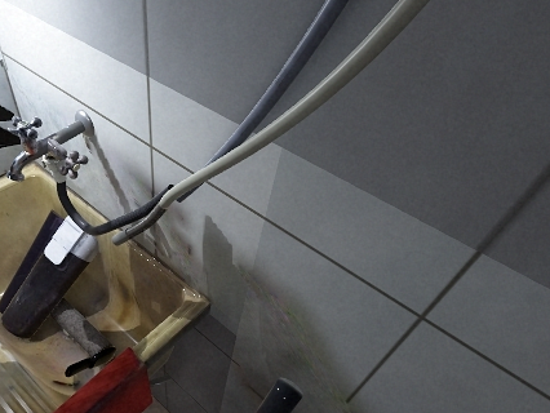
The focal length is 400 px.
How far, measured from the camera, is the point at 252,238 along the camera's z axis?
0.582 meters

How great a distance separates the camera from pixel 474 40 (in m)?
0.338

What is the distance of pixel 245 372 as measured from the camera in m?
0.804

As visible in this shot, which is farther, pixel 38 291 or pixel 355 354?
pixel 38 291

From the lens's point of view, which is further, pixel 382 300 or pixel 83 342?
pixel 83 342

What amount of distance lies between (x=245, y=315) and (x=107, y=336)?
460 millimetres

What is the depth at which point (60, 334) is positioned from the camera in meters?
0.904

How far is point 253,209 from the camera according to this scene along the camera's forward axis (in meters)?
0.553

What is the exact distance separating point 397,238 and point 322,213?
85 millimetres

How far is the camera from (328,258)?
0.514 meters

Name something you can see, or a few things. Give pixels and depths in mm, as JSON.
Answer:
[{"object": "drain pipe", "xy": [402, 10], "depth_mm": 328}, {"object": "dark water tank", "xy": [23, 315], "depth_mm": 837}, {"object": "gray roller brush", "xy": [92, 342], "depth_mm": 856}]

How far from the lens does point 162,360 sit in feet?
2.774

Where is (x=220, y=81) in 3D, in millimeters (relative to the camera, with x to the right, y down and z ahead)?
(-67, -139, 486)

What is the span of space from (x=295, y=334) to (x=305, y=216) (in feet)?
0.747

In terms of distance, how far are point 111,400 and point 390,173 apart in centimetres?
52.4

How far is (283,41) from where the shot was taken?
0.420m

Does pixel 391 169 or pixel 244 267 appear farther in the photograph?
pixel 244 267

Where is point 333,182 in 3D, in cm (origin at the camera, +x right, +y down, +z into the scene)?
(5.8, -2.2, 45.9)
